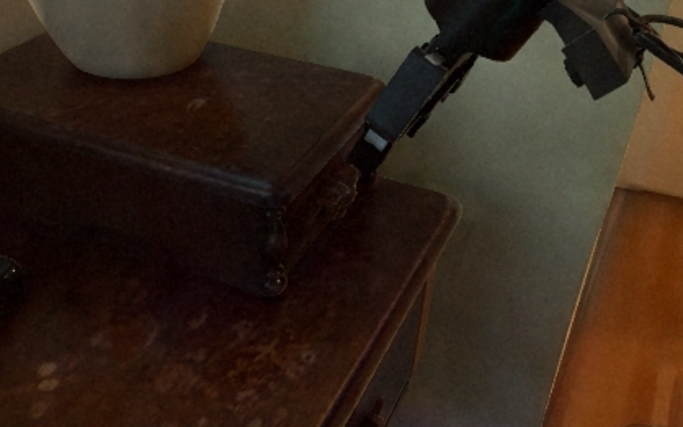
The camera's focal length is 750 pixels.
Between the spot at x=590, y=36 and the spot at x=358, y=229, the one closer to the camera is the spot at x=590, y=36.
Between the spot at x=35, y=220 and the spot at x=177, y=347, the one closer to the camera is the spot at x=177, y=347.
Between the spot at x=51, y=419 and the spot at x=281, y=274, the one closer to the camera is the spot at x=51, y=419.
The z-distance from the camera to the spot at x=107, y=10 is 638mm.
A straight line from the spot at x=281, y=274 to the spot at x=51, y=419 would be 218mm long.
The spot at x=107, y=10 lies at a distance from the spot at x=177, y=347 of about 293mm.
